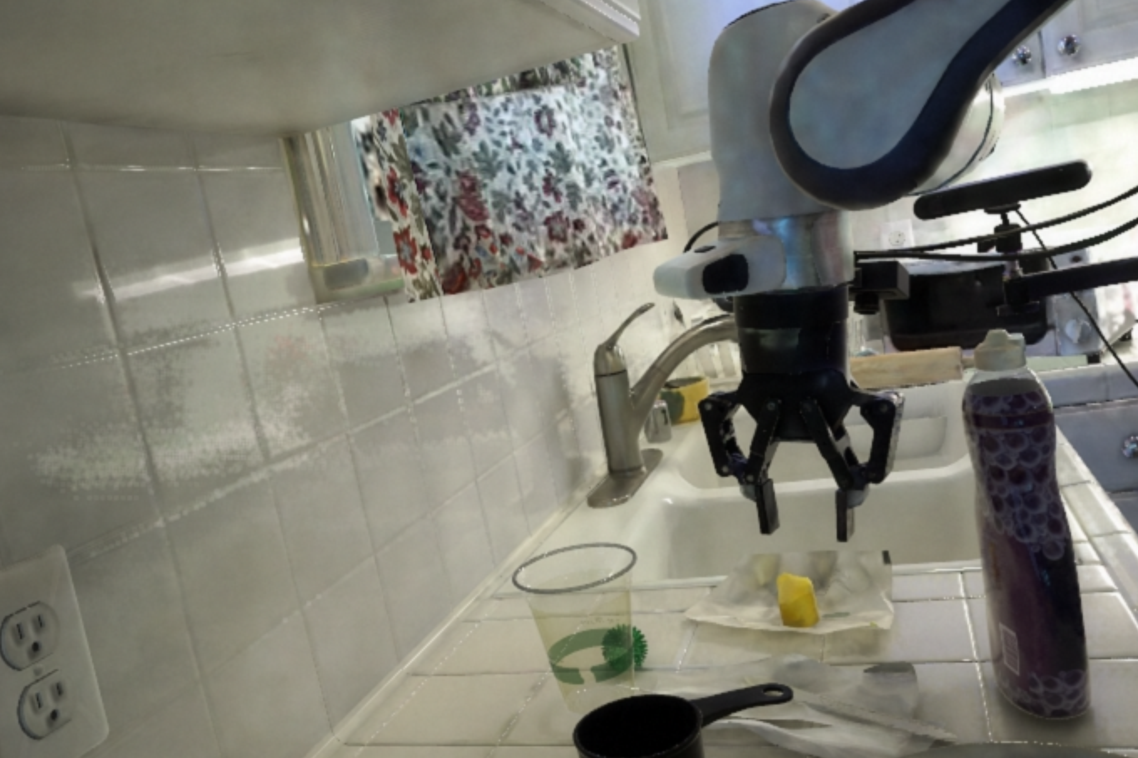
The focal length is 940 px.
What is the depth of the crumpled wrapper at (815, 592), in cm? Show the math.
Real size ≈ 16.0 cm
Endpoints: (709, 592), (891, 592)
Size in pixels = 891 − 709 = 182 px
Distance from the camera = focal length × real size / size in pixels = 940 × 16.0 / 182 = 82.6 cm
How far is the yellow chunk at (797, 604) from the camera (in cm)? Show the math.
Real size ≈ 4.5 cm
Endpoints: (792, 575), (802, 627)
Size in pixels = √((802 − 792)² + (627 − 575)²) = 53 px
Distance from the camera = focal length × real size / size in pixels = 940 × 4.5 / 53 = 79.8 cm
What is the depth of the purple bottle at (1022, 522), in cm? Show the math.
Real size ≈ 21.7 cm
Endpoints: (1004, 371), (1047, 719)
Size in pixels = √((1047 − 1004)² + (719 − 371)²) = 351 px
Distance from the camera = focal length × real size / size in pixels = 940 × 21.7 / 351 = 58.1 cm
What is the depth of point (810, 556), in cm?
84.0
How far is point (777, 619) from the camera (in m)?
0.803
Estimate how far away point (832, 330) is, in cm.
61.9
